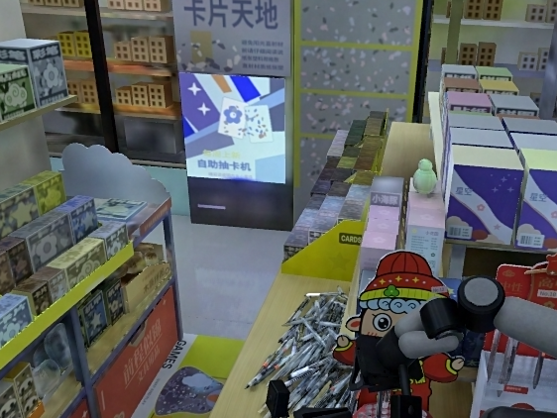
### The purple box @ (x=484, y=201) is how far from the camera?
It's roughly 1059 mm from the lens.

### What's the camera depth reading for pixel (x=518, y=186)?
Approximately 1028 mm.

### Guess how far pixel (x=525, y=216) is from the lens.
About 1040 mm.

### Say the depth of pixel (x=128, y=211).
Somewhere near 2346 mm.

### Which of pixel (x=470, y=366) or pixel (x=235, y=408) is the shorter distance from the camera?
Pixel (x=470, y=366) is nearer.

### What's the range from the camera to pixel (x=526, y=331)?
Its depth is about 677 mm.

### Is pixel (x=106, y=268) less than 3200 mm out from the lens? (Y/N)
Y.

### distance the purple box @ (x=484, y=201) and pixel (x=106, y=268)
Best guess: 1274 mm.

